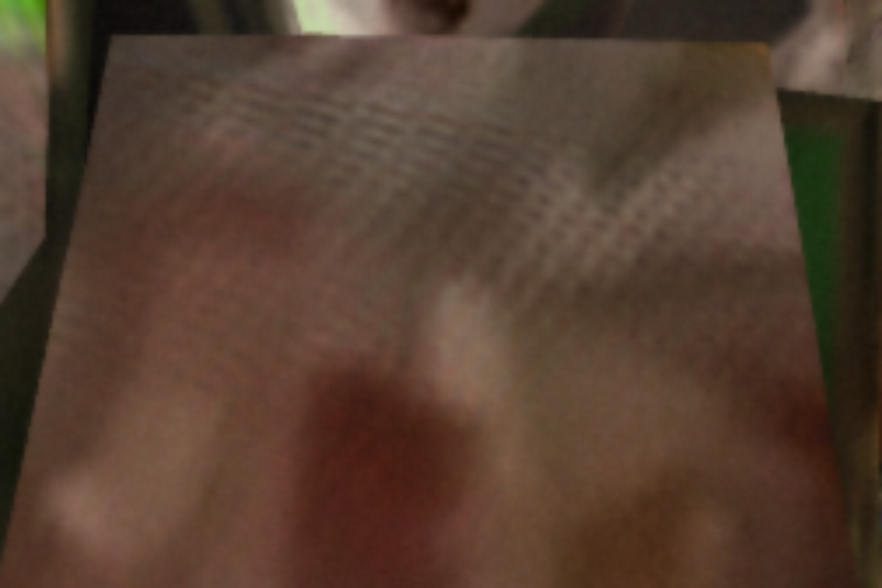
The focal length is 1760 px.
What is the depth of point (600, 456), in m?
0.104
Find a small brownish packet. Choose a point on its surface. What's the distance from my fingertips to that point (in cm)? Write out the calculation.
Where the fingertips would meet: pixel (356, 487), depth ~ 9.6 cm
Small brownish packet: pixel (421, 425), depth ~ 10.1 cm
Forward = object depth - fingertip depth = 10.1 - 9.6 = 0.5 cm
Right of the fingertips ~ 0.4 cm
Down from the fingertips ~ -0.3 cm
Total distance = sqrt(forward**2 + right**2 + down**2) = sqrt(0.5**2 + 0.4**2 + (-0.3)**2) = 0.7 cm
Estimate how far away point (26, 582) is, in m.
0.094
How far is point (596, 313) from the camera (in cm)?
10.7
